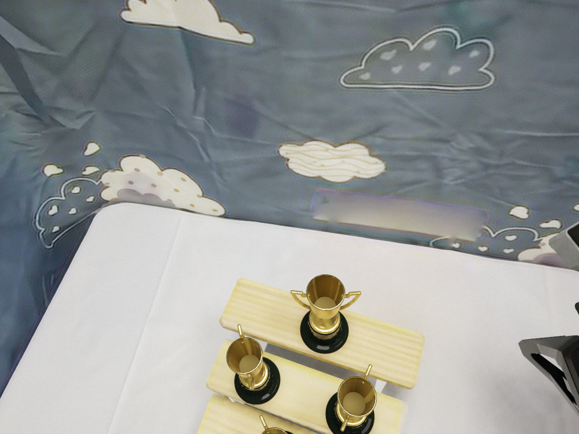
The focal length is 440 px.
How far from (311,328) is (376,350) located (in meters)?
0.07

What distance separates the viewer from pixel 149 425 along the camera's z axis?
0.53m

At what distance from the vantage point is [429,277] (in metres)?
0.61

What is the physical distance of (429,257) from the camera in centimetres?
63.1

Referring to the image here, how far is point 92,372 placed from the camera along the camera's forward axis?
1.872ft

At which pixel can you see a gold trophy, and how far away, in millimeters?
(356, 406), 388 millimeters

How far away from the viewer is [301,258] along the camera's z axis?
642 millimetres

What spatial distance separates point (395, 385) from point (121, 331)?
36.7 cm

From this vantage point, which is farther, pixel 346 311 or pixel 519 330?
pixel 519 330

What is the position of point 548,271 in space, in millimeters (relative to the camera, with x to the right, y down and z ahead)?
(359, 75, 611)

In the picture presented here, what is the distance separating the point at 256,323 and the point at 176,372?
189 mm

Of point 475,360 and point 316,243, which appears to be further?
point 316,243

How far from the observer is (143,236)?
26.68 inches

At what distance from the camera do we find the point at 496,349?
0.56 metres

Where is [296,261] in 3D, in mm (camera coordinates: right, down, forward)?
(11, 65, 639)

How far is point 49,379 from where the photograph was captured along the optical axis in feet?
1.86

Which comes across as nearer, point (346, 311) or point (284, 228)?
point (346, 311)

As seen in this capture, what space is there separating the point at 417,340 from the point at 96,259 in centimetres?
47.8
